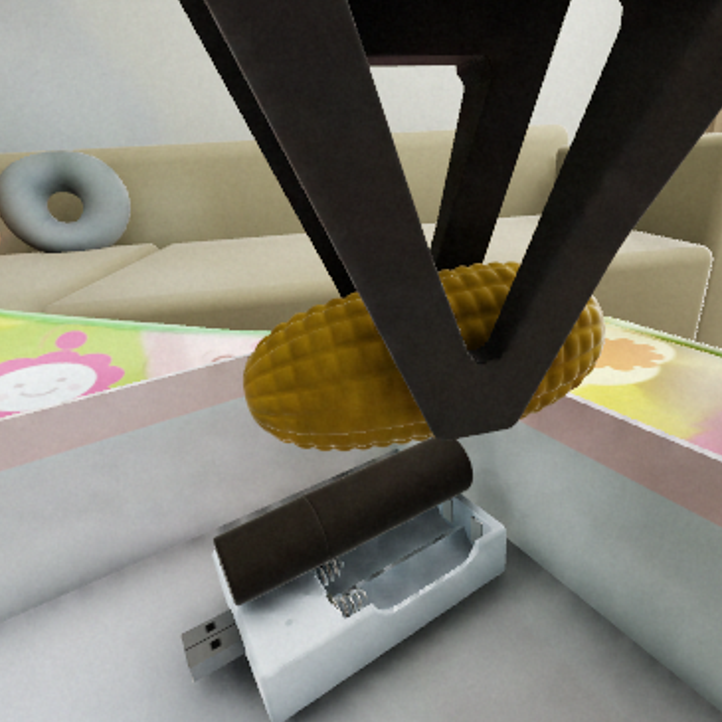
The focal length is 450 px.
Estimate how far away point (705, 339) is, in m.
1.018
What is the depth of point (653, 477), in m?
0.103
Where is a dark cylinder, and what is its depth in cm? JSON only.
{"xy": [386, 495], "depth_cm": 12.7}
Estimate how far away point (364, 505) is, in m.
0.124
